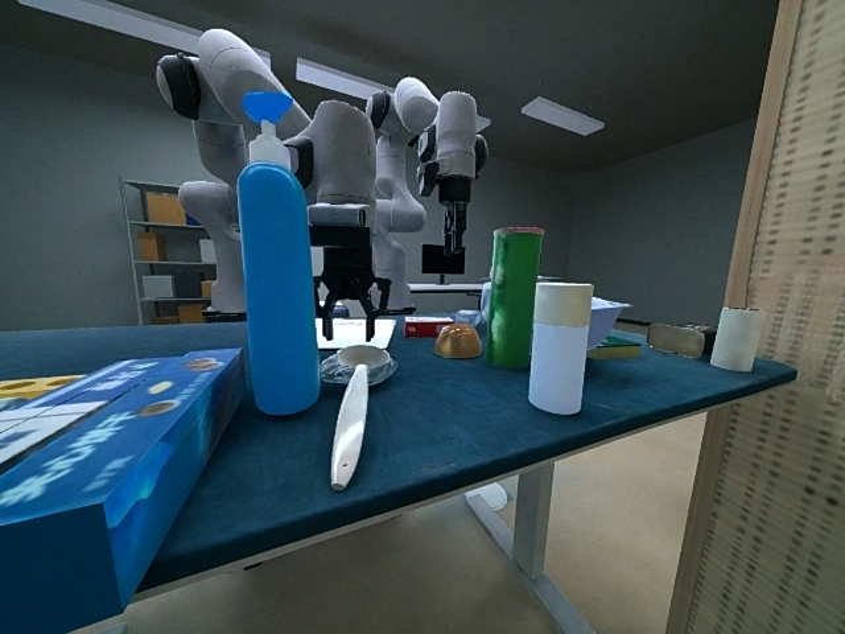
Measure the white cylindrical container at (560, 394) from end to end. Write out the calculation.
Real span ≈ 9.0 cm
Opposite edges: (554, 413), (561, 326)
Span in the image = sqrt((561 - 554)^2 + (413 - 326)^2) = 87 px
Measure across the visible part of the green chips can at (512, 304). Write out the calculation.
Real span ≈ 19.7 cm
Opposite edges: (508, 368), (518, 232)
Span in the image = sqrt((518 - 508)^2 + (368 - 232)^2) = 136 px
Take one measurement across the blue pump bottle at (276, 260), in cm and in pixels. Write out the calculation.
Real span ≈ 28.9 cm
Opposite edges: (264, 91), (288, 414)
Span in the image = sqrt((288 - 264)^2 + (414 - 91)^2) = 324 px
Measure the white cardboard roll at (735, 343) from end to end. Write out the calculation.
Real span ≈ 9.8 cm
Opposite edges: (729, 369), (744, 307)
Span in the image = sqrt((744 - 729)^2 + (369 - 307)^2) = 64 px
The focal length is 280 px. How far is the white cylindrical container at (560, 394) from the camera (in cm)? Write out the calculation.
Depth = focal length * real span / span in the image = 280 * 9.0 / 87 = 29.0 cm
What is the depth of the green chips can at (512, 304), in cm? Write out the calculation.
Depth = focal length * real span / span in the image = 280 * 19.7 / 136 = 40.6 cm
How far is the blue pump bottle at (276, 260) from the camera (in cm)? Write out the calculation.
Depth = focal length * real span / span in the image = 280 * 28.9 / 324 = 25.0 cm
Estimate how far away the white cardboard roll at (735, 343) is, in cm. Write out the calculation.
Depth = focal length * real span / span in the image = 280 * 9.8 / 64 = 42.9 cm
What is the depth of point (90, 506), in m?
0.105
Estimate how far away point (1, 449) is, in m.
0.145
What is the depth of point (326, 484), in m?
0.187
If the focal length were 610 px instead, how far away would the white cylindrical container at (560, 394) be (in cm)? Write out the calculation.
Depth = focal length * real span / span in the image = 610 * 9.0 / 87 = 63.1 cm
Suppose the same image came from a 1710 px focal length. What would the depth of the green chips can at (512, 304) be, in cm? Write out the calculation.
Depth = focal length * real span / span in the image = 1710 * 19.7 / 136 = 247.7 cm
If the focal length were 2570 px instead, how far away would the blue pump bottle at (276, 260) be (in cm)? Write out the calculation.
Depth = focal length * real span / span in the image = 2570 * 28.9 / 324 = 229.2 cm
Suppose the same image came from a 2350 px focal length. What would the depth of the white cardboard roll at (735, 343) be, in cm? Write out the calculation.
Depth = focal length * real span / span in the image = 2350 * 9.8 / 64 = 359.8 cm
